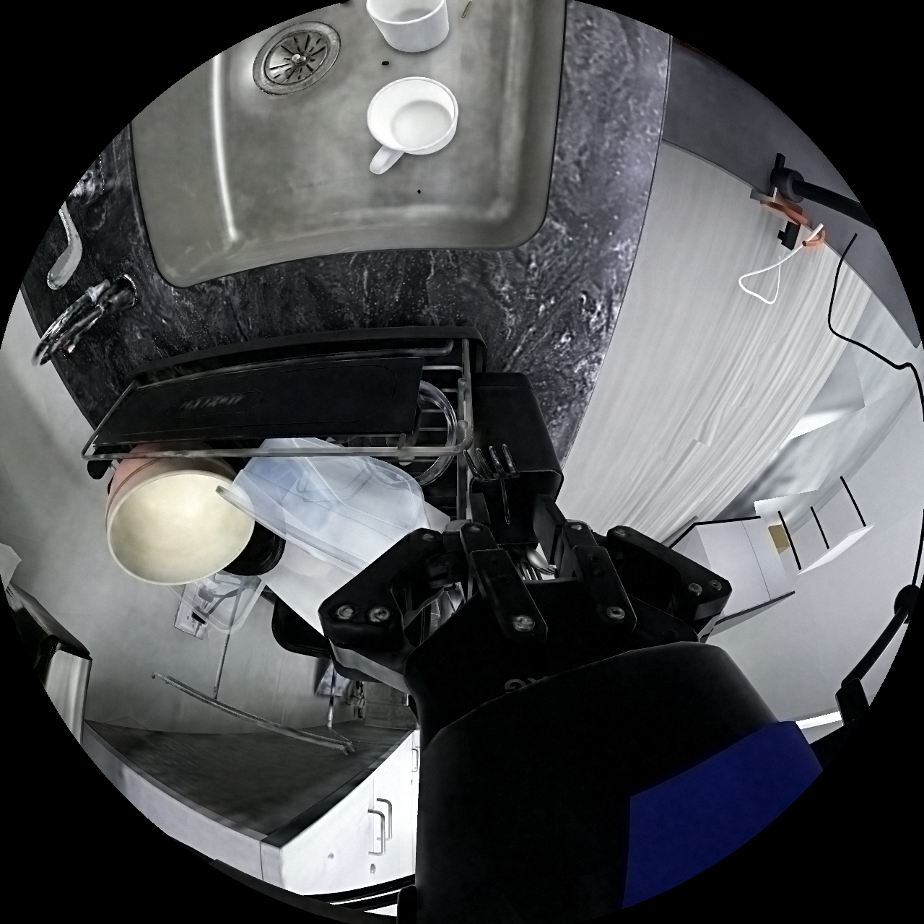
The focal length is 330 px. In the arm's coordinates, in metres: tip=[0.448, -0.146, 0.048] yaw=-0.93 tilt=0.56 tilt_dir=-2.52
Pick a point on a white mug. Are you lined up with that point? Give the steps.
White mug: pixel (415, 115)
Going straight down, the gripper lands at: (506, 475)
Error right in the picture ≈ -0.084 m
Error up in the picture ≈ 0.230 m
Picture right, in the arm's axes = (cos(yaw), sin(yaw)) = (cos(-0.93), sin(-0.93)) = (0.598, -0.802)
Picture up, in the arm's axes = (-sin(yaw), cos(yaw)) = (0.802, 0.598)
Move = error right × picture right + error up × picture up = -0.084 × (0.598, -0.802) + 0.230 × (0.802, 0.598) = (0.134, 0.205) m
Goal = tip + move = (0.448, -0.146) + (0.134, 0.205) = (0.582, 0.059) m
Length of the move = √(0.134² + 0.205²) = 0.245 m
Lined up (within 0.02 m)? 0.245 ≥ 0.02, so no
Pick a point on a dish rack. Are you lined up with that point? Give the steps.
Dish rack: pixel (315, 395)
Going straight down, the gripper lands at: (506, 475)
Error right in the picture ≈ -0.124 m
Error up in the picture ≈ 0.021 m
Picture right, in the arm's axes = (cos(yaw), sin(yaw)) = (cos(-0.93), sin(-0.93)) = (0.598, -0.802)
Picture up, in the arm's axes = (-sin(yaw), cos(yaw)) = (0.802, 0.598)
Move = error right × picture right + error up × picture up = -0.124 × (0.598, -0.802) + 0.021 × (0.802, 0.598) = (-0.057, 0.112) m
Goal = tip + move = (0.448, -0.146) + (-0.057, 0.112) = (0.391, -0.034) m
Length of the move = √((-0.057)² + 0.112²) = 0.126 m
Lined up (within 0.02 m)? 0.126 ≥ 0.02, so no
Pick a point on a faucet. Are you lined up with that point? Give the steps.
Faucet: pixel (132, 296)
Going straight down, the gripper lands at: (506, 475)
Error right in the picture ≈ -0.395 m
Error up in the picture ≈ 0.105 m
Picture right, in the arm's axes = (cos(yaw), sin(yaw)) = (cos(-0.93), sin(-0.93)) = (0.598, -0.802)
Picture up, in the arm's axes = (-sin(yaw), cos(yaw)) = (0.802, 0.598)
Move = error right × picture right + error up × picture up = -0.395 × (0.598, -0.802) + 0.105 × (0.802, 0.598) = (-0.152, 0.380) m
Goal = tip + move = (0.448, -0.146) + (-0.152, 0.380) = (0.296, 0.234) m
Length of the move = √((-0.152)² + 0.380²) = 0.409 m
Lined up (within 0.02 m)? 0.409 ≥ 0.02, so no
